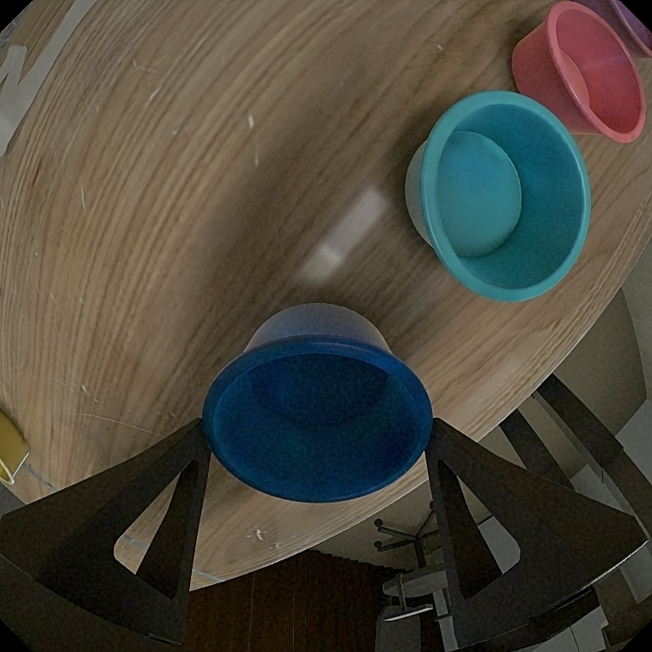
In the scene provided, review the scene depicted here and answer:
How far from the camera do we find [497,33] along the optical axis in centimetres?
8.1

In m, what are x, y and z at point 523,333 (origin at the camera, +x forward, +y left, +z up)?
(0.148, -0.113, -0.004)

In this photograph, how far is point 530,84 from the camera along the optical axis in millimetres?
82

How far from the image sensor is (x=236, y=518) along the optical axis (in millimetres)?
216

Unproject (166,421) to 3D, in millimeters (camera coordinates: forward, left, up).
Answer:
(169, 102, -61)

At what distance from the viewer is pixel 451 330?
0.480 feet

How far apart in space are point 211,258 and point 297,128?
6.9 centimetres

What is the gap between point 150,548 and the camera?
0.212ft

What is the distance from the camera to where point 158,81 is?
9.2 cm

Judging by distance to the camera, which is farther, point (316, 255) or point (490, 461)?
point (316, 255)

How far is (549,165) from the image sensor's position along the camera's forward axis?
86 millimetres

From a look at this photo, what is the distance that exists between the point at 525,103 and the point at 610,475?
46.3 centimetres

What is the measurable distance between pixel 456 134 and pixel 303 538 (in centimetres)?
31.6

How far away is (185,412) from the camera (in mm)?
166

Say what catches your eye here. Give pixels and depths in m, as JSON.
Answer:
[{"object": "teal cup", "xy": [491, 158], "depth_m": 0.107}, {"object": "blue cup", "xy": [320, 418], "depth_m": 0.146}, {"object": "pink cup", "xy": [568, 83], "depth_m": 0.060}]

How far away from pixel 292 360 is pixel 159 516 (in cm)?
24.6

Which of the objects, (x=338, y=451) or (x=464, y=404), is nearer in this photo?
(x=338, y=451)

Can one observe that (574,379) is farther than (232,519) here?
Yes
